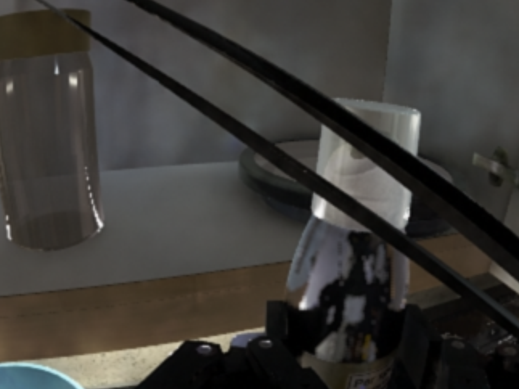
(1) Tell me how far into the scene the tall clear jar at [57, 82] sits, measured from the camera.
Solution: approx. 0.270 meters
(2) How much up-down offset separates the tall clear jar at [57, 82] from the TCP's approach line in the tool frame?
Solution: 0.131 meters up
(3) Sideways distance, fingertips to the tall clear jar at [57, 82]?
Solution: 0.201 meters left
